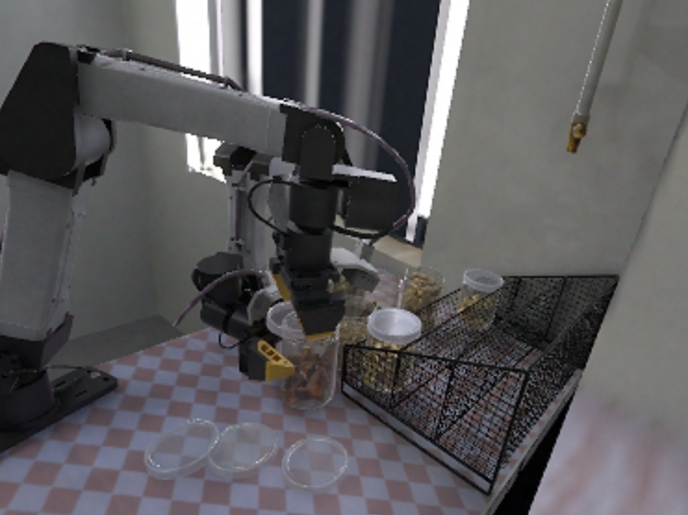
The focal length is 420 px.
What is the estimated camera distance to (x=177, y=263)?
2122 mm

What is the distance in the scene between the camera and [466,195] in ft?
3.041

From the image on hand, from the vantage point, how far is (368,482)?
0.540 meters

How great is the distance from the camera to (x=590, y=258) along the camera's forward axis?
0.734 meters

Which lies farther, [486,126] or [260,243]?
[486,126]

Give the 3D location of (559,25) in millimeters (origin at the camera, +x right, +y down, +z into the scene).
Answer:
(393, -422, 712)

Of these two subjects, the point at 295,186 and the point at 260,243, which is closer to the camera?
the point at 295,186

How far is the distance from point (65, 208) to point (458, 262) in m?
0.730

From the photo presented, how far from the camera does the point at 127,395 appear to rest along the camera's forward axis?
691 mm

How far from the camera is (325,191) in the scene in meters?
0.505

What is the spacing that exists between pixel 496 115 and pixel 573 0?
233 millimetres

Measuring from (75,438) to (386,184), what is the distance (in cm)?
51.4

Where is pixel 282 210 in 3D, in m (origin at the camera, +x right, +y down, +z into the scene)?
(-0.108, -0.093, 0.901)

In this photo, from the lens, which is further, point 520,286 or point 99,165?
point 520,286

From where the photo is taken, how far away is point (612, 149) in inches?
26.51

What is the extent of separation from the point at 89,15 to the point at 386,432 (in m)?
1.930

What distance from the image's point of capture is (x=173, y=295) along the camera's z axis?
2237 mm
